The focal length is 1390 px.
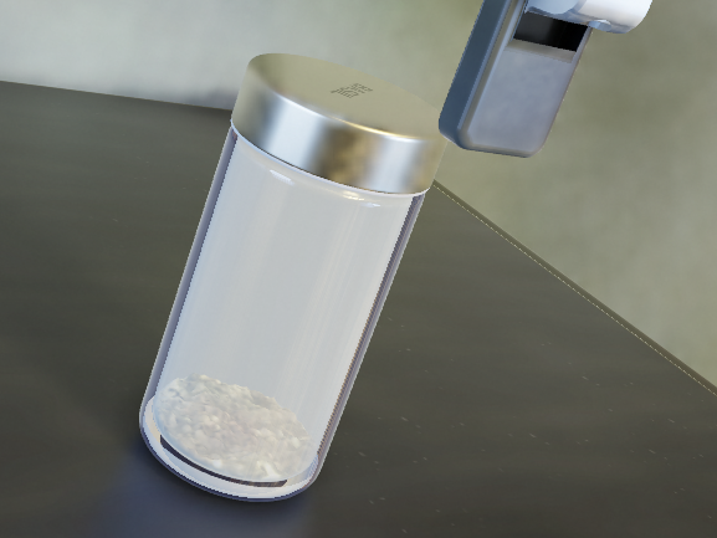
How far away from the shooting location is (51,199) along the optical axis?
0.429 metres

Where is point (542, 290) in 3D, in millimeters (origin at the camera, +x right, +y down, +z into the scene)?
(66, 8, 506)

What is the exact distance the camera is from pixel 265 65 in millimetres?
287

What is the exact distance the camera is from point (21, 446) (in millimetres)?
298

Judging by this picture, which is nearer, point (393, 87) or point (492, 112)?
point (492, 112)

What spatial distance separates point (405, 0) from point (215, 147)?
5.10 inches

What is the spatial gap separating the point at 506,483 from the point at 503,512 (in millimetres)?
15

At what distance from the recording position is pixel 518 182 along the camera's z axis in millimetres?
703

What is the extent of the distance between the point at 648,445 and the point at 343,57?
0.257 meters

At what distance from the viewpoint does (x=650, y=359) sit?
47.8 centimetres

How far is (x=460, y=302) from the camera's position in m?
0.467

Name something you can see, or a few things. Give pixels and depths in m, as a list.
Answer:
- clear jar (298, 241): 0.280 m

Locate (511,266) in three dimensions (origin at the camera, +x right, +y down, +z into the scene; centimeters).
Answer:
(5.6, -0.1, 51.8)

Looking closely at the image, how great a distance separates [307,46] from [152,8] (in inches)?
3.06

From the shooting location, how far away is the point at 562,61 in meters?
0.251

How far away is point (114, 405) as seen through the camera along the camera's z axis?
0.327 meters

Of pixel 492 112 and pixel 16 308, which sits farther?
pixel 16 308

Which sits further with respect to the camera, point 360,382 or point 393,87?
point 360,382
